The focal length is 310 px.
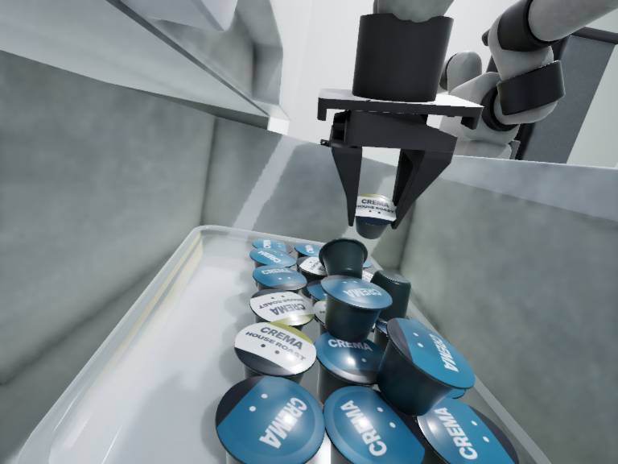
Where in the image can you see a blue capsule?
(254,404)

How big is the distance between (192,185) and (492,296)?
0.28 m

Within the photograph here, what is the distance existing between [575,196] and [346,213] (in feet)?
0.77

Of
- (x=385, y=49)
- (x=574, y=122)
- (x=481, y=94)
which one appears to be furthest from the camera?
(x=574, y=122)

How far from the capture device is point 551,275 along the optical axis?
0.16 m

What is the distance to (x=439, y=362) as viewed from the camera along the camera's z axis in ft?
0.40

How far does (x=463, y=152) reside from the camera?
701mm

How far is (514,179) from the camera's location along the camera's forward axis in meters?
0.20

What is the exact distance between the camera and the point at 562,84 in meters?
0.54

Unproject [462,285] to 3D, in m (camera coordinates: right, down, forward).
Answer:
(0.118, 0.041, 0.241)

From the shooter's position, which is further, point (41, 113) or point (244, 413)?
point (41, 113)

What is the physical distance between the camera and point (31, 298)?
0.476 ft

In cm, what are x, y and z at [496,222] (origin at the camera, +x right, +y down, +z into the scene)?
(12.9, -0.6, 21.4)

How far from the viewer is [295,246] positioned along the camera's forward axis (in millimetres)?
299

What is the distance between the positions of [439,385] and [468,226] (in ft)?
0.54

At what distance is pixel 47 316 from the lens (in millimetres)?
157

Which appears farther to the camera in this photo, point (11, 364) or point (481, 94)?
point (481, 94)

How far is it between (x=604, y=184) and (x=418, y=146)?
9.3cm
